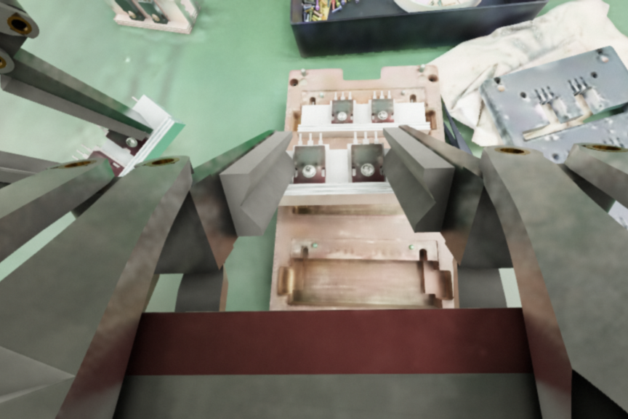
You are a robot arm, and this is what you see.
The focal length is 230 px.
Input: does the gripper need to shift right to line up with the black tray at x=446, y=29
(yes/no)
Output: Yes
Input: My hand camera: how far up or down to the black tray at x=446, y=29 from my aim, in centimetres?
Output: Up 7.3 cm
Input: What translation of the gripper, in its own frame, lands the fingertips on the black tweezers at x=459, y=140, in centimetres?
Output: Right 10.2 cm, down 1.2 cm, forward 7.8 cm
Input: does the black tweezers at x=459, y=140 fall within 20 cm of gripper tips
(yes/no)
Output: Yes
